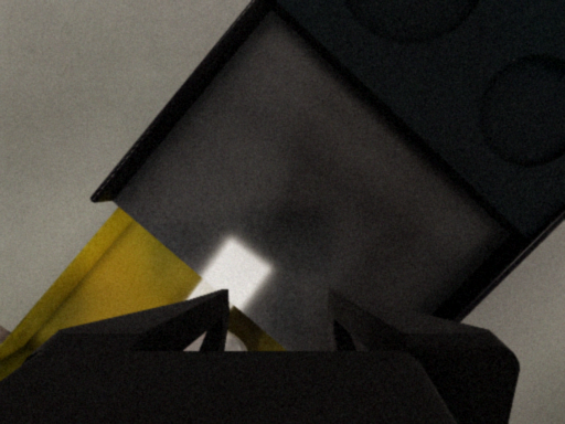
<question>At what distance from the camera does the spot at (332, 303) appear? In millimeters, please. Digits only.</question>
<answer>120</answer>
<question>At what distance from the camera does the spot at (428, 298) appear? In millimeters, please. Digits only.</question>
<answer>188</answer>
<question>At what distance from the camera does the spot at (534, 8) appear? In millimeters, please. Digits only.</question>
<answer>157</answer>
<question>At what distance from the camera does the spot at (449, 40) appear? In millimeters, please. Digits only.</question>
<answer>159</answer>
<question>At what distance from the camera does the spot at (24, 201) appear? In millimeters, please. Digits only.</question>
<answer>248</answer>
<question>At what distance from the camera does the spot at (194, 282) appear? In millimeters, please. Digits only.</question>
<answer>244</answer>
